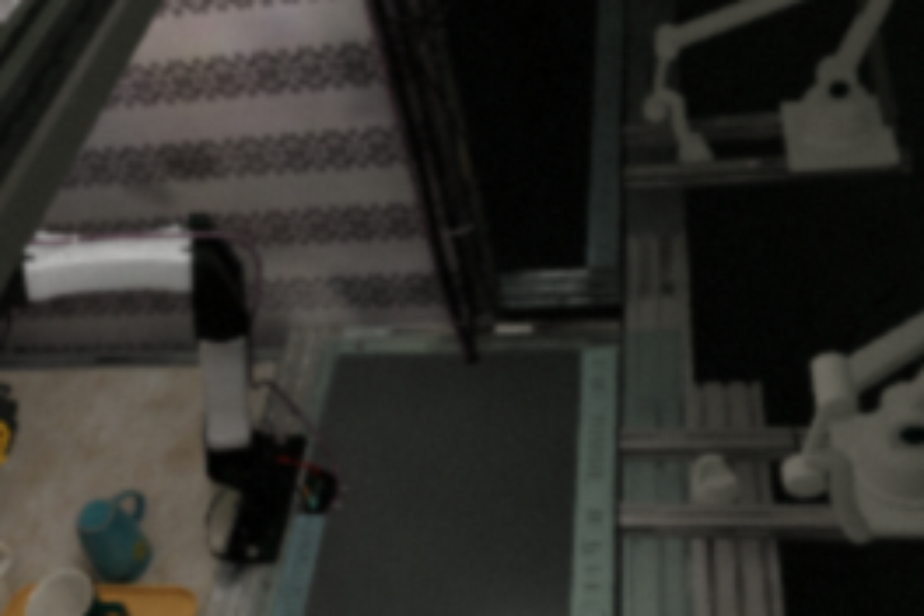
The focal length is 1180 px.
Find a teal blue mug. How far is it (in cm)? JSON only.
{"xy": [124, 561], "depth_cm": 151.2}
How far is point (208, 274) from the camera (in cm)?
129.0
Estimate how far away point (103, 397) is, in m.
1.81
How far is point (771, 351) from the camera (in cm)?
257.4
